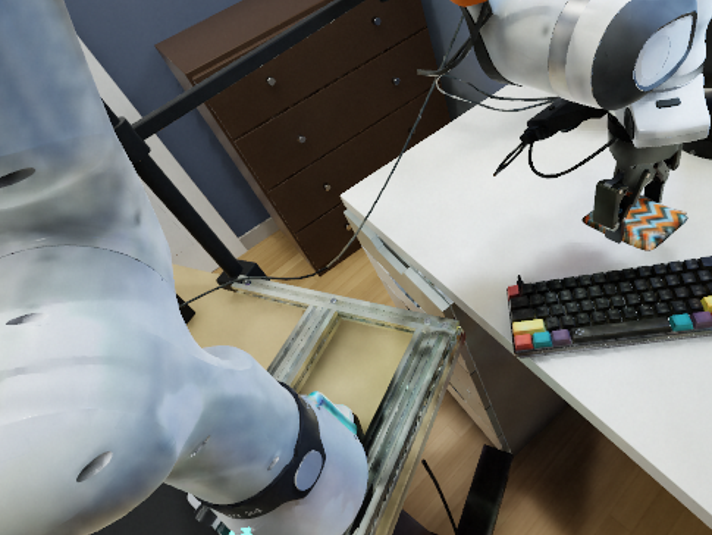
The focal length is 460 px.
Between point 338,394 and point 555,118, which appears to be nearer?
point 555,118

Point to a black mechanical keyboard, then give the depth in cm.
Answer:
(585, 319), 54.9 cm

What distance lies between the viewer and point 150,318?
26.4 centimetres

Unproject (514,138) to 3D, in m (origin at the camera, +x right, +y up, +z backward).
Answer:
(0.330, 0.263, -0.896)

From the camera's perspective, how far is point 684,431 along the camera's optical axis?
0.451 meters

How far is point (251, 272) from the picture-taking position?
33.53 inches

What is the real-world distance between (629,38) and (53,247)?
1.307 ft

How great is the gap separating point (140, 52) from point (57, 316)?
69.00 inches

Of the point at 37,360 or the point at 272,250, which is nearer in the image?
the point at 37,360

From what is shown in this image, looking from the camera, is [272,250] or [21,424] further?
[272,250]

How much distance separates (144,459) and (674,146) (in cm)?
54.0

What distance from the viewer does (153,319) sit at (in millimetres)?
265

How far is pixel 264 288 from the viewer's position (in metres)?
0.807

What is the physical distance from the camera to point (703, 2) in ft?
1.122

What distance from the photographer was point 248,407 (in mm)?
356

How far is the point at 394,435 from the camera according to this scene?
21.63 inches

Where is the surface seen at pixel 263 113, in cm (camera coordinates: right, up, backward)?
(-27.1, 48.0, -149.1)

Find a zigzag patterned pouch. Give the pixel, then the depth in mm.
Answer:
[645,228], 530 mm

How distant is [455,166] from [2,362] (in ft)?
2.666
